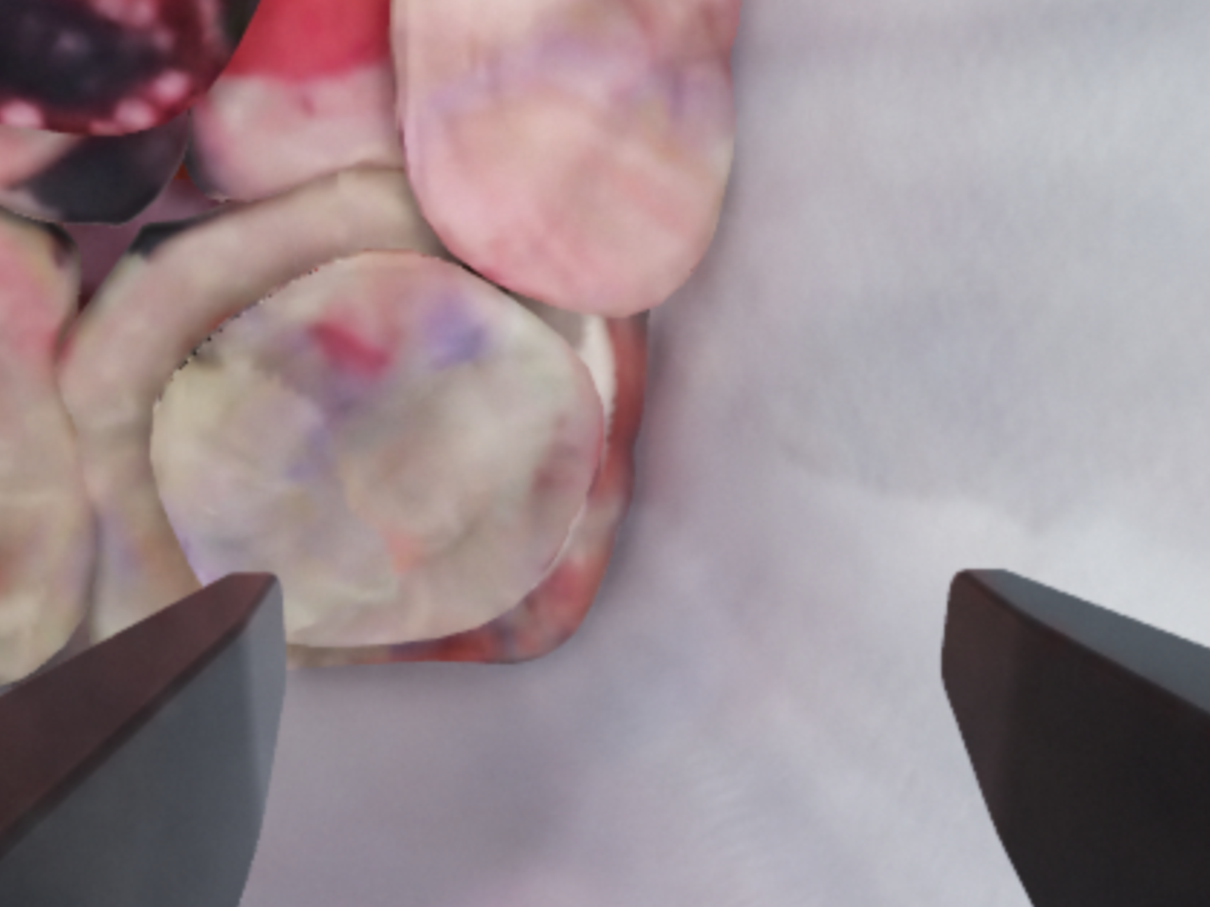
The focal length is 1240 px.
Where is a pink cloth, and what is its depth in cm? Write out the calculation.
Position in the image: (550, 33)
Edges: (393, 77), (729, 77)
Size in the image = 729 − 393 = 336 px
Physical size ≈ 9.0 cm
Distance from the camera = focal length × physical size ÷ size in the image = 1240 × 9.0 ÷ 336 = 33.2 cm
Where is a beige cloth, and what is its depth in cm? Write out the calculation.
Position in the image: (391, 530)
Edges: (202, 338), (548, 568)
Size in the image = √((548 − 202)² + (568 − 338)²) = 415 px
Physical size ≈ 11.6 cm
Distance from the camera = focal length × physical size ÷ size in the image = 1240 × 11.6 ÷ 415 = 34.7 cm
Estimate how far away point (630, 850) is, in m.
0.28
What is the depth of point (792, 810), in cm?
27.8
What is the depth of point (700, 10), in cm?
32.6
